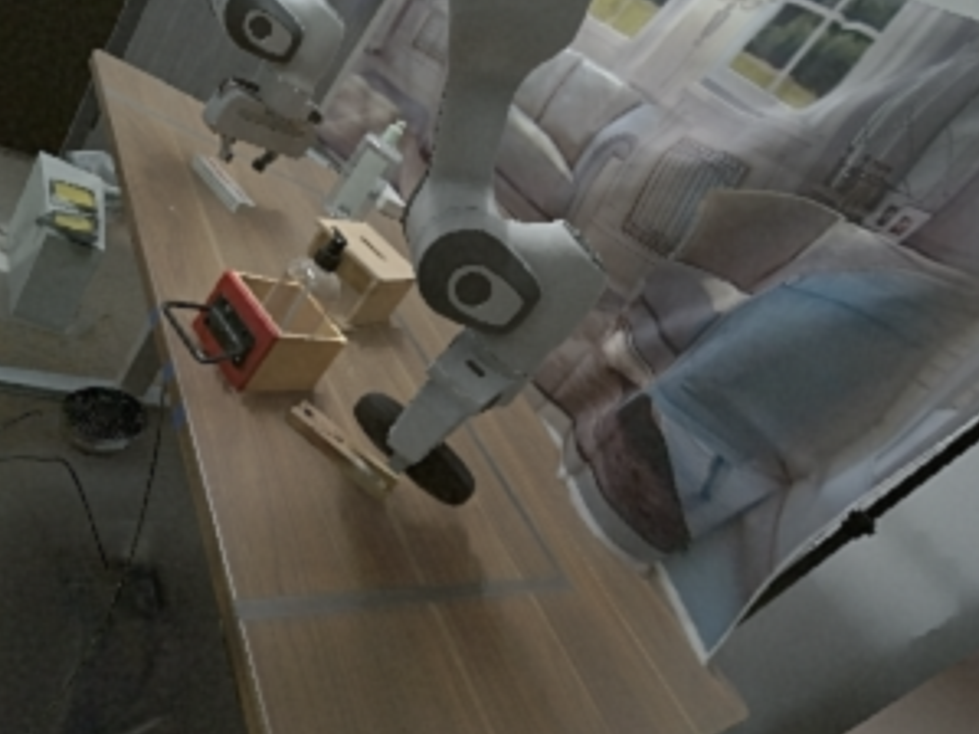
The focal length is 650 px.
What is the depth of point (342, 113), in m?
1.850
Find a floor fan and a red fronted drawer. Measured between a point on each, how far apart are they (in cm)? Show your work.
Floor fan: pixel (99, 407), depth ≈ 166.2 cm
Red fronted drawer: pixel (266, 358), depth ≈ 73.1 cm
Offset across the image ≈ 72.7 cm
Depth offset = 166.2 - 73.1 = 93.1 cm
Distance = √(offset across the image² + depth offset²) = √(72.7² + 93.1²) = 118.1 cm
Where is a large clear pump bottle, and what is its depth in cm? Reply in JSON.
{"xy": [384, 162], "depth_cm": 134.1}
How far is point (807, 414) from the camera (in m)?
0.908
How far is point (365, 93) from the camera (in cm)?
180.0
